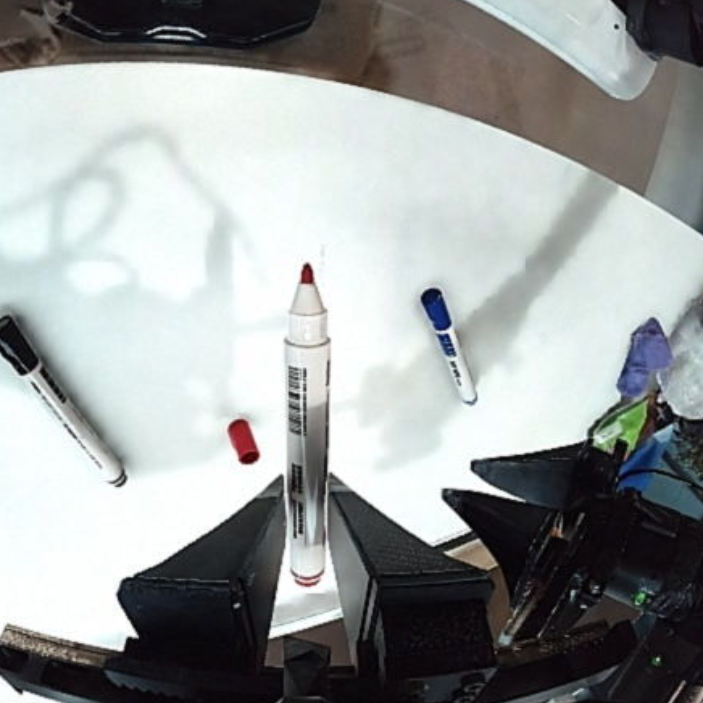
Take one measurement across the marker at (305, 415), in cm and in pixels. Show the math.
True size ≈ 1.4 cm
Edges: (285, 415), (328, 415)
Size in the image = 328 - 285 = 43 px
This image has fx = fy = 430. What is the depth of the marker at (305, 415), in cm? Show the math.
Depth = focal length · true size / size in the image = 430 · 1.4 / 43 = 14.0 cm
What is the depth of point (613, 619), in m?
0.617
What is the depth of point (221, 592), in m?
0.079
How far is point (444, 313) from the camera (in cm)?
28.1
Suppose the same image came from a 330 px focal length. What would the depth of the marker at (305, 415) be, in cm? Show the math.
Depth = focal length · true size / size in the image = 330 · 1.4 / 43 = 10.7 cm
